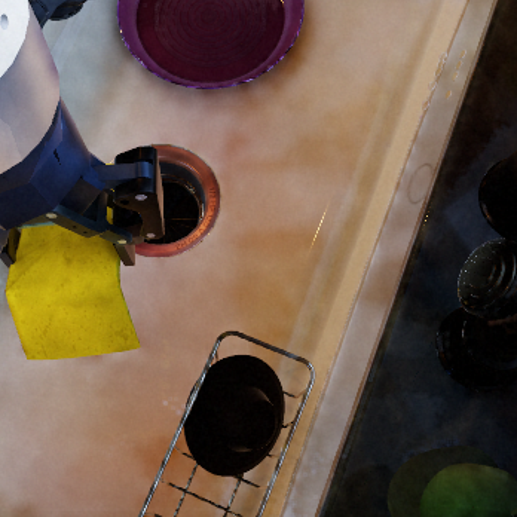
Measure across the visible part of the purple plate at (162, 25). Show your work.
True span ≈ 18.5 cm
Opposite edges: (117, 17), (302, 17)
Apparent span = 302 - 117 = 185 px
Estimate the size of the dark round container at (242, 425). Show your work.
True span ≈ 8.5 cm
Opposite edges: (212, 473), (262, 359)
Apparent span = √((262 - 212)² + (473 - 359)²) = 124 px
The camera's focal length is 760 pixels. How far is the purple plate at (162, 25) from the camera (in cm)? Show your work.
Depth = focal length × true span / apparent span = 760 × 18.5 / 185 = 76.0 cm
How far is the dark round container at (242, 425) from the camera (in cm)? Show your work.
Depth = focal length × true span / apparent span = 760 × 8.5 / 124 = 52.1 cm
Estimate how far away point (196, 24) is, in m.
0.771
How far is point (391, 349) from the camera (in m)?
0.430
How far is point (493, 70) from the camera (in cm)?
48.6
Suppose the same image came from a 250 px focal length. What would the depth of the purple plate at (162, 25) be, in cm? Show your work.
Depth = focal length × true span / apparent span = 250 × 18.5 / 185 = 25.0 cm
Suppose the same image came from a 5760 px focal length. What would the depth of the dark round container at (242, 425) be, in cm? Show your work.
Depth = focal length × true span / apparent span = 5760 × 8.5 / 124 = 394.8 cm
